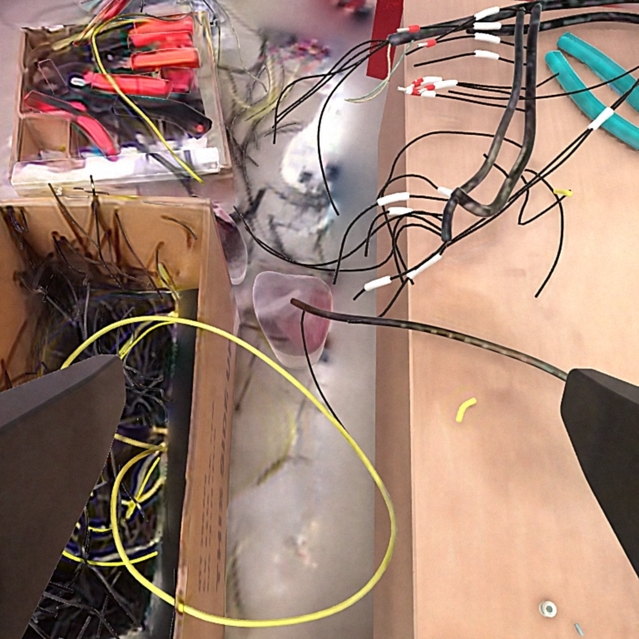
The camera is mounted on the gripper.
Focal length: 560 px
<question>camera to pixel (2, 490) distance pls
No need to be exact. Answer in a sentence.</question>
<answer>The camera sees pixel (2, 490) at a depth of 7 centimetres.</answer>
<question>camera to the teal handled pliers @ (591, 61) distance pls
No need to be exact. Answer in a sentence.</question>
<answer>The camera sees the teal handled pliers @ (591, 61) at a depth of 54 centimetres.</answer>
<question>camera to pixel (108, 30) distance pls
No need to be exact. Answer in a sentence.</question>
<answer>The camera sees pixel (108, 30) at a depth of 83 centimetres.</answer>
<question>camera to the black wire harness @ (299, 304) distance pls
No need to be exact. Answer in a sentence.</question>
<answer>The camera sees the black wire harness @ (299, 304) at a depth of 44 centimetres.</answer>
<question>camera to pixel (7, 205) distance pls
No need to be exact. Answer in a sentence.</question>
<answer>The camera sees pixel (7, 205) at a depth of 51 centimetres.</answer>
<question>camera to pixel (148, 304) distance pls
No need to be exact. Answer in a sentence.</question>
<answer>The camera sees pixel (148, 304) at a depth of 61 centimetres.</answer>
